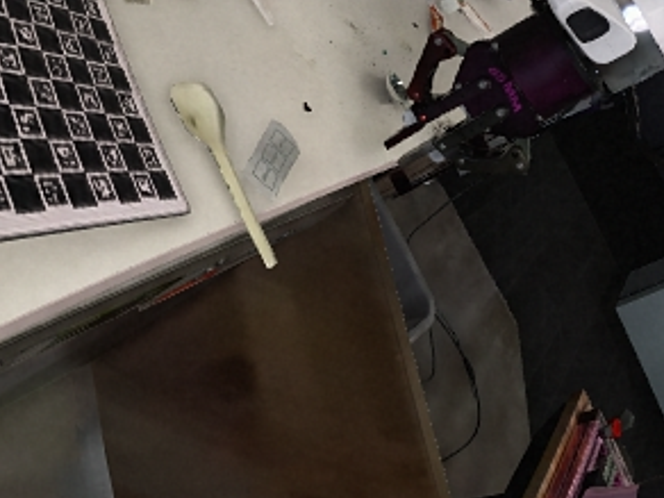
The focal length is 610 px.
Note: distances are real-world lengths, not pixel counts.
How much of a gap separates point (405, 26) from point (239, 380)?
51.1cm

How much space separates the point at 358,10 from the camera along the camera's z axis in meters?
0.69

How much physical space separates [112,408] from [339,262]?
0.59m

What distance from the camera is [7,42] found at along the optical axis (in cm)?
28.7

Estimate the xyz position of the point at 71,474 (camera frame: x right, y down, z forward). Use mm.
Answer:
(-514, 428, 1054)

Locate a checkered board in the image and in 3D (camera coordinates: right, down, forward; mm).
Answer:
(32, 121), at (-156, -64, 286)

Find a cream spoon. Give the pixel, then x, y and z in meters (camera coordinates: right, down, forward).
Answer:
(192,108), at (-0.105, -0.103, 0.435)

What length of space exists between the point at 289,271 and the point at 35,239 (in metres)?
0.40

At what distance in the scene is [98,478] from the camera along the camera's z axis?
3.577ft

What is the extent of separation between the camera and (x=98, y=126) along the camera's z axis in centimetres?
33.7

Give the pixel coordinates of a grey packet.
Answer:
(267, 160)

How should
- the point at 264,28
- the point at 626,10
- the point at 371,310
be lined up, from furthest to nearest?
the point at 371,310
the point at 264,28
the point at 626,10

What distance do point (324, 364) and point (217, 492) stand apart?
0.919ft

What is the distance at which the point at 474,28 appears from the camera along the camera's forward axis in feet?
3.26

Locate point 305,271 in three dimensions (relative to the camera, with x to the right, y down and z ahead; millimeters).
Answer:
(-29, 25, 677)

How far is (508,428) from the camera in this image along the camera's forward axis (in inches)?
86.71

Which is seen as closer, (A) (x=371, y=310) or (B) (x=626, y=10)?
(B) (x=626, y=10)

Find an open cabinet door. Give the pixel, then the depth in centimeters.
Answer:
[321,485], 63.3 centimeters

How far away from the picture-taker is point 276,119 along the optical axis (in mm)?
503

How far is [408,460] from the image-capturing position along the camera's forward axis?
1.824 feet
